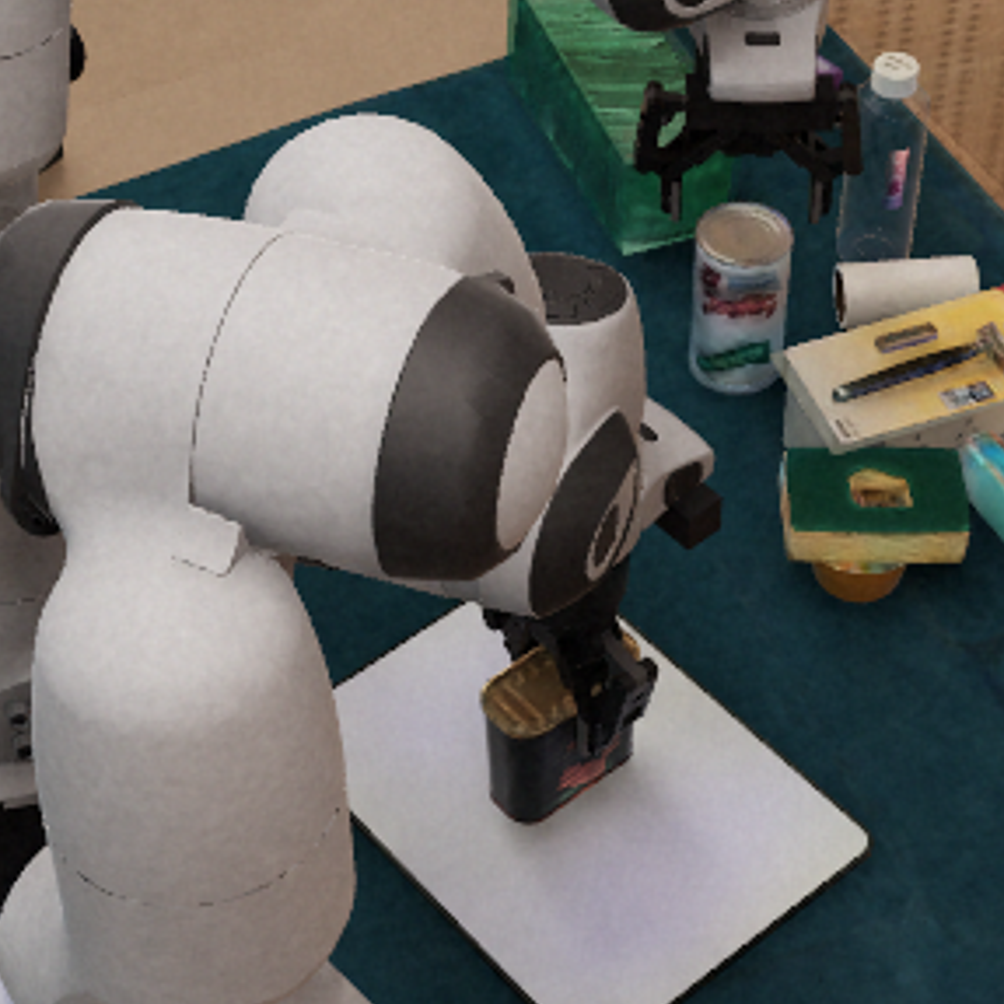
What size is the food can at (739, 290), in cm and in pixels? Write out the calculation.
Actual size ≈ 12.8 cm
Endpoints: (732, 384), (747, 203)
Size in pixels = √((747 - 732)² + (384 - 203)²) = 182 px
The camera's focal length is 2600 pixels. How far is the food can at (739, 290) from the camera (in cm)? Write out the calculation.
Distance = focal length × actual size / size in pixels = 2600 × 12.8 / 182 = 182.9 cm
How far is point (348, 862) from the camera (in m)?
0.958
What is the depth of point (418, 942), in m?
1.498
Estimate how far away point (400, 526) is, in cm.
85.5
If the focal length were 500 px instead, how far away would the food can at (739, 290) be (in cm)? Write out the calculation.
Distance = focal length × actual size / size in pixels = 500 × 12.8 / 182 = 35.2 cm
